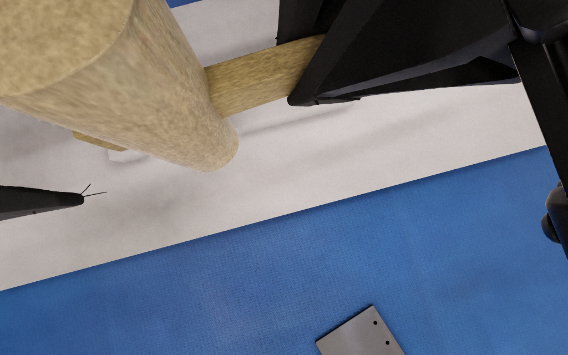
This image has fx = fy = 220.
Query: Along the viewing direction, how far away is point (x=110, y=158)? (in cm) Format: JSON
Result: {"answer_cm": 18.5}
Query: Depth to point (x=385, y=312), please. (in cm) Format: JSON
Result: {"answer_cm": 20.0}
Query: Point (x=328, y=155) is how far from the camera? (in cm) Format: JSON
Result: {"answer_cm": 19.8}
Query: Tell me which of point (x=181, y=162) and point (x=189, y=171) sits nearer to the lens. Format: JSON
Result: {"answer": "point (x=181, y=162)"}
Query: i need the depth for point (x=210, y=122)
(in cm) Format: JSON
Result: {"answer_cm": 9.1}
